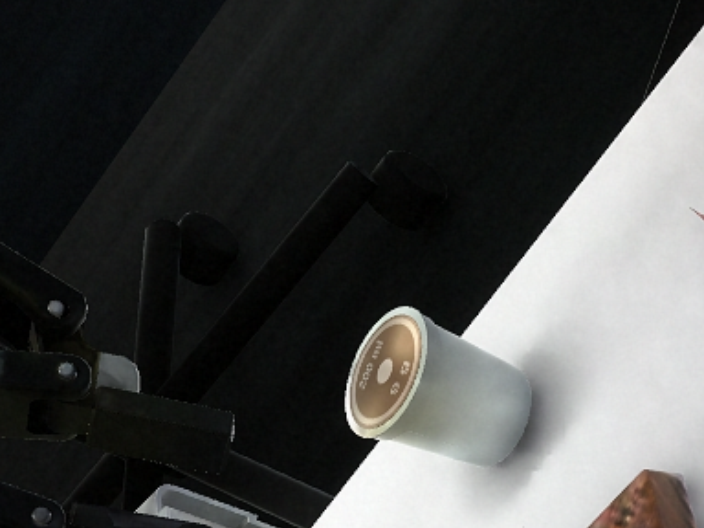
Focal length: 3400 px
### Can you tell how far the coffee pod at <385, 389> is from the camera?
Options: 1052 millimetres | 688 millimetres
1052 millimetres

### The spot at <648, 217> and the spot at <98, 385>: which is further from the camera?
Options: the spot at <98, 385> | the spot at <648, 217>
the spot at <648, 217>

### Quick one: depth of the spot at <679, 123>?
Options: 426 millimetres | 670 millimetres | 1055 millimetres | 271 millimetres
1055 millimetres

